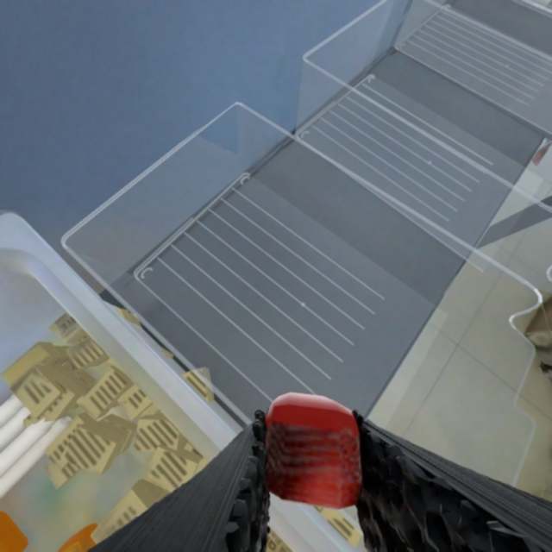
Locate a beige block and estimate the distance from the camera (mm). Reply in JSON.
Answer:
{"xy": [58, 474], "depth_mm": 169}

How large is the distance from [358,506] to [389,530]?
0.013 meters

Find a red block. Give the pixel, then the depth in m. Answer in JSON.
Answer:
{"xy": [310, 458], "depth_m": 0.048}

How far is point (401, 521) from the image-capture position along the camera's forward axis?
0.035m

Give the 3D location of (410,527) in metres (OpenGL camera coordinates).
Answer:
(0.021, -0.039, -0.033)

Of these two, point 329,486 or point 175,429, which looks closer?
point 329,486

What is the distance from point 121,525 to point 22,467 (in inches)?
4.03

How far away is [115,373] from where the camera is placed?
0.557 feet

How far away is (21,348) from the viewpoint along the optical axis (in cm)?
16.7

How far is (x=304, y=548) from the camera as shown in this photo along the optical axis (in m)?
0.092

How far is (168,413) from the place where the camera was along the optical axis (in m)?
0.104

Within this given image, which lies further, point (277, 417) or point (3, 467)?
point (3, 467)

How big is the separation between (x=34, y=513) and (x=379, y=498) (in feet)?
0.933

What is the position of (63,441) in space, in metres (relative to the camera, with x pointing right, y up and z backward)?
(-0.170, -0.132, -0.173)

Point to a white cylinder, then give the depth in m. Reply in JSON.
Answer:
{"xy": [25, 461], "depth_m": 0.169}

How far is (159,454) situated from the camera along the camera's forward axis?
0.155 metres

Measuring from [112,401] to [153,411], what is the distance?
1.56 inches

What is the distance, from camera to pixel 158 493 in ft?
0.520

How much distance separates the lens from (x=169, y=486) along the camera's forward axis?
150mm

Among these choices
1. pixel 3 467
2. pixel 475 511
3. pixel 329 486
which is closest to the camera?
pixel 475 511
